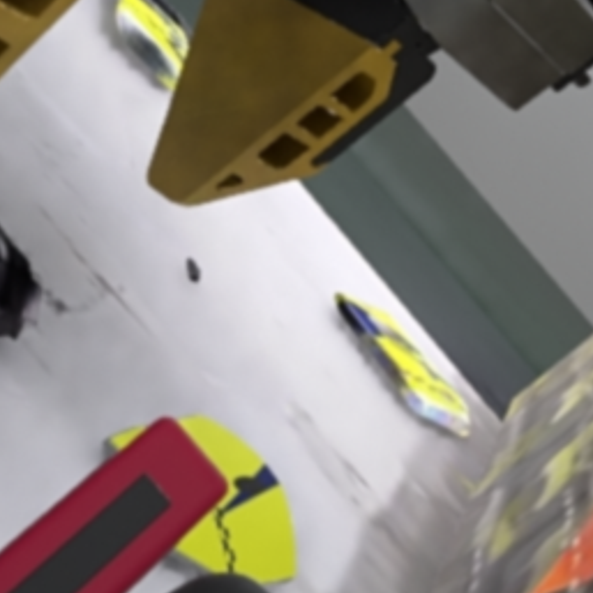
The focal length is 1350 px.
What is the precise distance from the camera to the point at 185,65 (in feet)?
1.105

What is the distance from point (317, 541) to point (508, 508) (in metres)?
0.082

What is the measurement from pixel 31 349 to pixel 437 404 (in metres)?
0.220

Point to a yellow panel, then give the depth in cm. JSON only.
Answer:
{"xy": [155, 35], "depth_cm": 51.4}

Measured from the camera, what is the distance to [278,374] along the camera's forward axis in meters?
0.414

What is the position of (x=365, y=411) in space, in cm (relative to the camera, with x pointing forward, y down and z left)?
(45.4, 3.8, -2.3)

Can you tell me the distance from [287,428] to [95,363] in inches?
3.24

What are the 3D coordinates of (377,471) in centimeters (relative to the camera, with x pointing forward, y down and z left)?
(42.5, 5.4, -2.5)

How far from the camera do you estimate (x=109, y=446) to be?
0.299m

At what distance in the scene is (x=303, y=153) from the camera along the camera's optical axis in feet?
1.078

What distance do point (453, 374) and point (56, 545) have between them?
0.450 metres

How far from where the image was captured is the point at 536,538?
0.352m

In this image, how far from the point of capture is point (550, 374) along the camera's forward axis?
0.603 meters

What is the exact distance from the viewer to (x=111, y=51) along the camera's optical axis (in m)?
0.504

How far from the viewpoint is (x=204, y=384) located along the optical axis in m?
0.367
